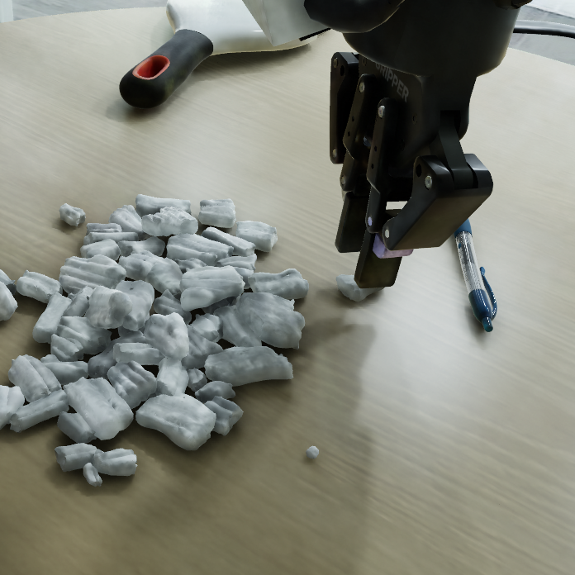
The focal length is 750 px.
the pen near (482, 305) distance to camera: 41.5 cm
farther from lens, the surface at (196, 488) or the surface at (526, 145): the surface at (526, 145)
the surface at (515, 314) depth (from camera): 43.1 cm
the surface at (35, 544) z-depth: 28.2 cm
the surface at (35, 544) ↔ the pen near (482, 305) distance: 25.7 cm
